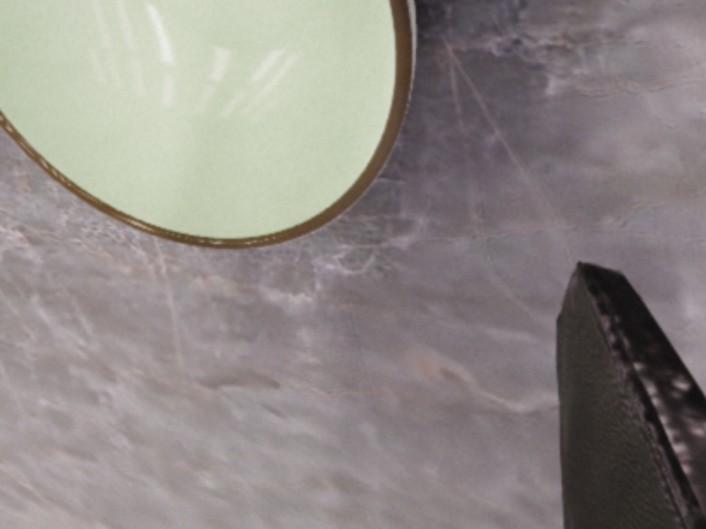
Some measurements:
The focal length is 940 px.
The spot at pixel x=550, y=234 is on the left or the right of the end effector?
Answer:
Right.
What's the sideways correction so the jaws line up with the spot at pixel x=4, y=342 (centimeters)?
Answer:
Left: 11.7 cm.
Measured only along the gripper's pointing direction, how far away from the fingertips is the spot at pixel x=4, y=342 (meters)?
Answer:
0.223 m.
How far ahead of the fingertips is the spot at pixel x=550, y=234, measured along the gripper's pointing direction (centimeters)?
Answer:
12.9 cm.
